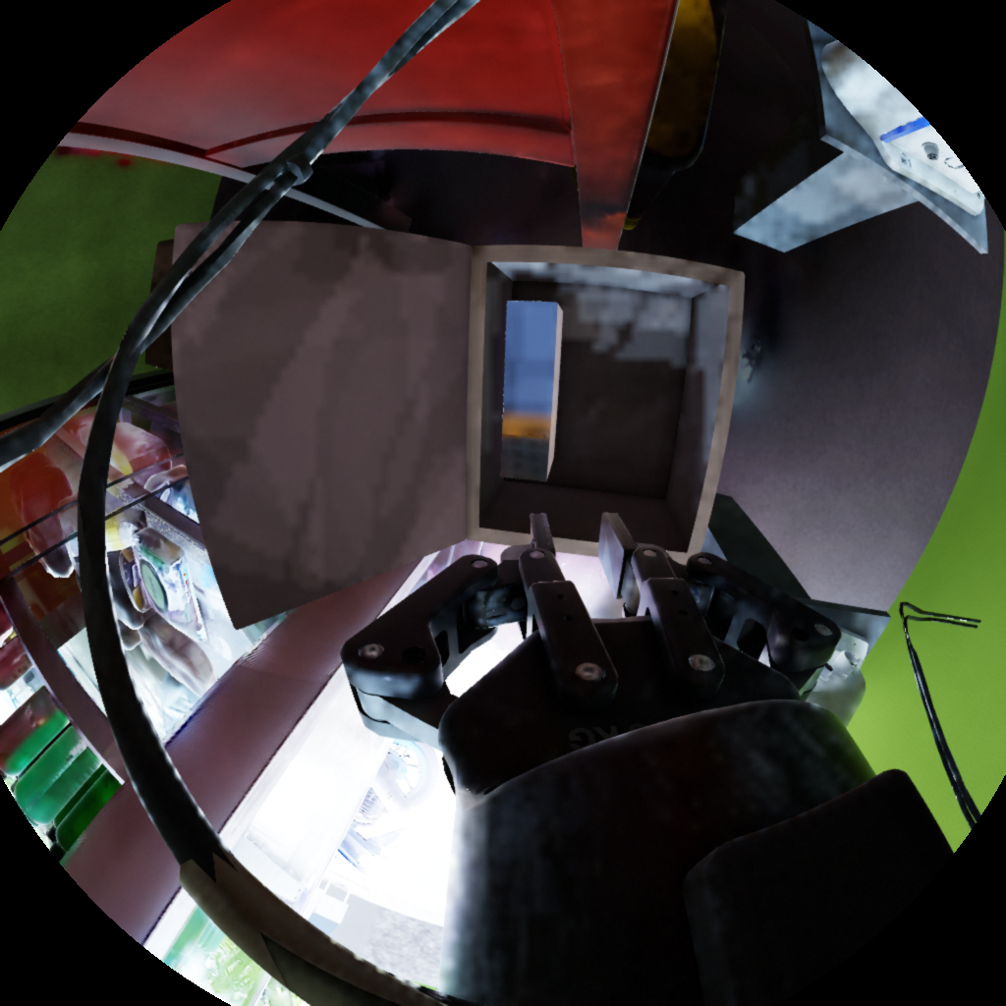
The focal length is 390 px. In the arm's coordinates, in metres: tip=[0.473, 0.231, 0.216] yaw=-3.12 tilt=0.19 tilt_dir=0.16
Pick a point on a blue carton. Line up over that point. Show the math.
Blue carton: pixel (532, 364)
Going straight down, the gripper lands at: (583, 420)
Gap right in the image ≈ -0.048 m
Gap up in the image ≈ 0.063 m
Image right, in the arm's axes = (cos(yaw), sin(yaw)) = (cos(-3.12), sin(-3.12)) = (-1.000, -0.022)
Image up, in the arm's axes = (-sin(yaw), cos(yaw)) = (0.022, -1.000)
Move = gap right × image right + gap up × image up = -0.048 × (-1.000, -0.022) + 0.063 × (0.022, -1.000) = (0.049, -0.062) m
Target = tip + move = (0.473, 0.231) + (0.049, -0.062) = (0.522, 0.169) m
Distance to move = √(0.049² + (-0.062)²) = 0.079 m
Lined up to begin with (within 0.02 m)? 0.079 ≥ 0.02, so no
